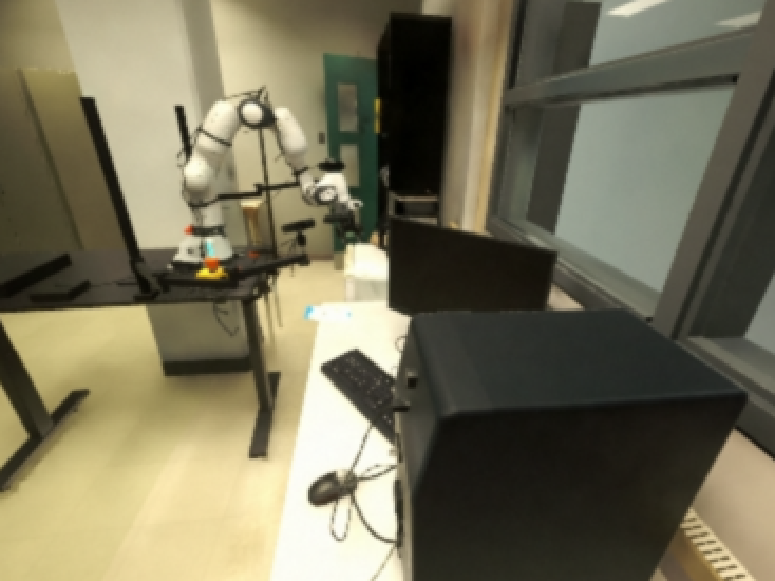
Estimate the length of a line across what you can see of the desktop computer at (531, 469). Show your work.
Physical span ≈ 46.5 cm
Edges: (394, 473), (713, 464)
Span in the image = √((713 - 394)² + (473 - 464)²) = 319 px
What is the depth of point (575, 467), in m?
0.478
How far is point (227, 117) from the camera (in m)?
1.327
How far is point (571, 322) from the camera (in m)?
0.617
